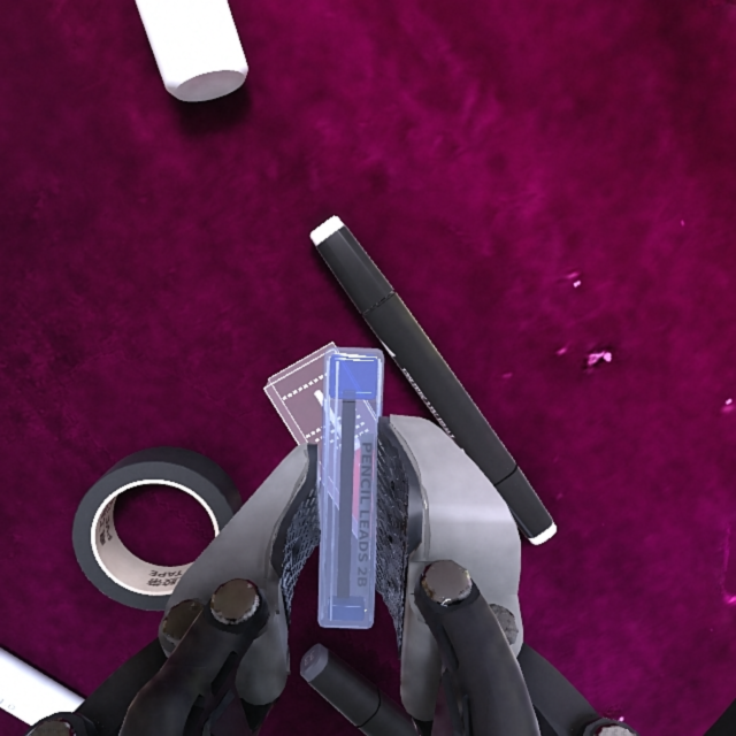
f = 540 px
closer: the black marker at 435,372 or the spot at pixel 304,493:
the spot at pixel 304,493
nearest to cam (the small white dropper bottle at 209,37|the black tape roll at 108,566):
the small white dropper bottle
lens-to-spot at pixel 421,553 distance:
9.5 centimeters
the spot at pixel 474,505 distance from lens:
9.4 centimeters
